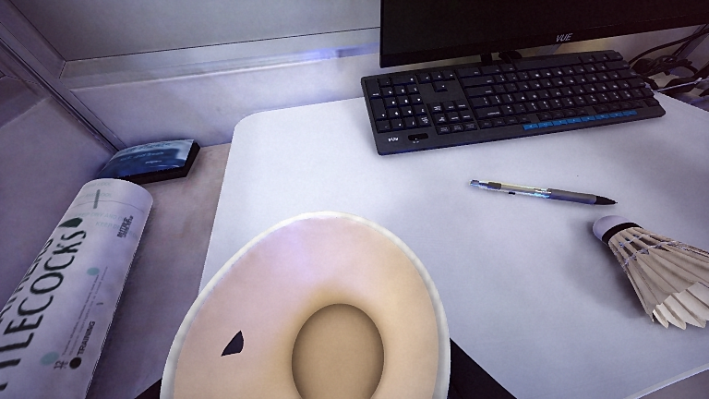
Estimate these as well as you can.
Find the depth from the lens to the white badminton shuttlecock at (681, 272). 139 millimetres.
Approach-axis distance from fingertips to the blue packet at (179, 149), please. 310 millimetres.
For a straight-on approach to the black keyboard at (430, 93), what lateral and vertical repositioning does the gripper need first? 131 millimetres to the right / 116 millimetres up.
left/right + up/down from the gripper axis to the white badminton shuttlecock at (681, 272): 218 millimetres to the right / 12 millimetres down.
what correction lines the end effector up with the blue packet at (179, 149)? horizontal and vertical 274 millimetres to the left / 34 millimetres up.
